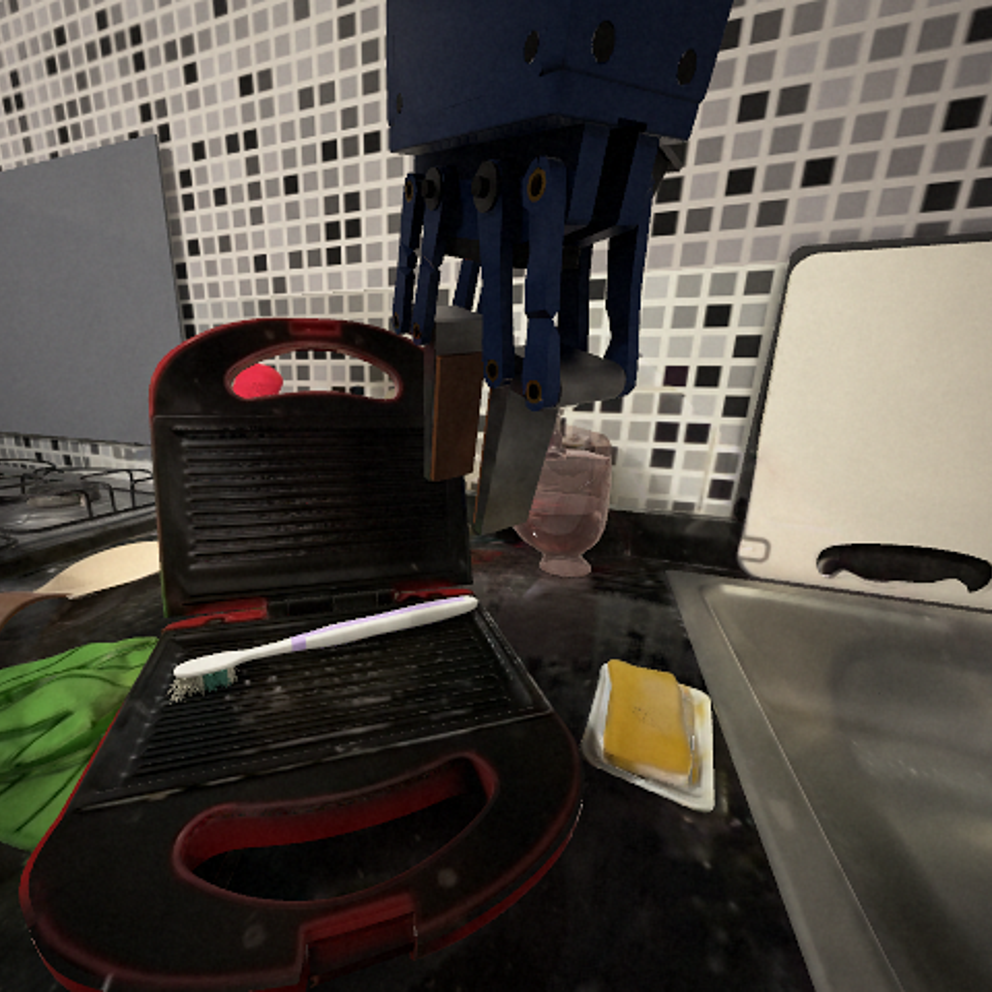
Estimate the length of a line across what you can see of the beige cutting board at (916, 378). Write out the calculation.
Real size ≈ 33.6 cm
Edge pixels: (916, 246), (916, 598)
Size in the image = 598 - 246 = 352 px
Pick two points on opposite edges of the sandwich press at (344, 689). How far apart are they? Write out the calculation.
Real size ≈ 24.8 cm
Edge pixels: (157, 641), (580, 751)
Size in the image = sqrt((580 - 157)^2 + (751 - 641)^2) = 437 px
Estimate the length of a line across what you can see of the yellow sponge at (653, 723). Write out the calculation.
Real size ≈ 4.5 cm
Edge pixels: (605, 720), (685, 726)
Size in the image = sqrt((685 - 605)^2 + (726 - 720)^2) = 80 px
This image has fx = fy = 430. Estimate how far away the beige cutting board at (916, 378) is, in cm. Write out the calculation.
Distance from the camera = focal length * real size / size in the image = 430 * 33.6 / 352 = 41.0 cm
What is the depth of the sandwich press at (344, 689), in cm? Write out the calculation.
Distance from the camera = focal length * real size / size in the image = 430 * 24.8 / 437 = 24.4 cm
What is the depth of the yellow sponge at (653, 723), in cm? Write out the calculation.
Distance from the camera = focal length * real size / size in the image = 430 * 4.5 / 80 = 24.2 cm
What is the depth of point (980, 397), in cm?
39.0
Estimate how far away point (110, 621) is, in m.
0.37
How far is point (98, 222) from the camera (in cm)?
71.5
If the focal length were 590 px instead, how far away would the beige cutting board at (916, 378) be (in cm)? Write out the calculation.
Distance from the camera = focal length * real size / size in the image = 590 * 33.6 / 352 = 56.3 cm
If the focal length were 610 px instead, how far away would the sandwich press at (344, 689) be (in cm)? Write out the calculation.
Distance from the camera = focal length * real size / size in the image = 610 * 24.8 / 437 = 34.6 cm
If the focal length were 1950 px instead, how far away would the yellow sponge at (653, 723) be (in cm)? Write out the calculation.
Distance from the camera = focal length * real size / size in the image = 1950 * 4.5 / 80 = 109.7 cm
